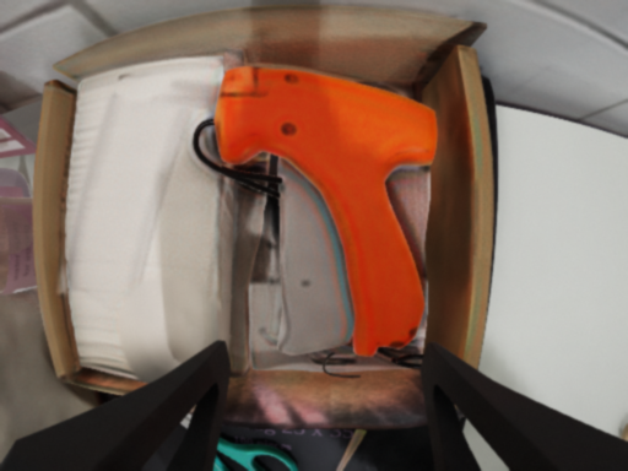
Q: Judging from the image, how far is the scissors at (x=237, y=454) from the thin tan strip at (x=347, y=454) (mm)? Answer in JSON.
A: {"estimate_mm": 72}
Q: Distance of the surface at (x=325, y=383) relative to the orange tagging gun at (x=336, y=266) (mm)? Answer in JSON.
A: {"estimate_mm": 60}
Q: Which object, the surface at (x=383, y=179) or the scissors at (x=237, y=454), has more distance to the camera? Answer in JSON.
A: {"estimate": "scissors at (x=237, y=454)"}
